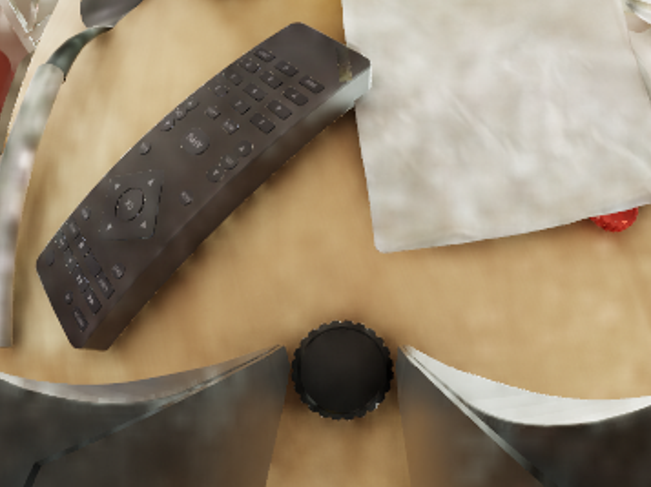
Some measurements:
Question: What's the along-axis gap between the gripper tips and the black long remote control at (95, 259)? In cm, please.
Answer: roughly 1.4 centimetres

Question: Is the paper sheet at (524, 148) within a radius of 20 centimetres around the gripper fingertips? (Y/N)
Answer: Y

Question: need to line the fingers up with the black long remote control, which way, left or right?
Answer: left

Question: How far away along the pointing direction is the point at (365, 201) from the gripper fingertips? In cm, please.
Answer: roughly 4.8 centimetres

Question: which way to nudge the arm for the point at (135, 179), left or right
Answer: left

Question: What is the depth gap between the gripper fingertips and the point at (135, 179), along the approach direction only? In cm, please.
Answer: roughly 3.8 centimetres

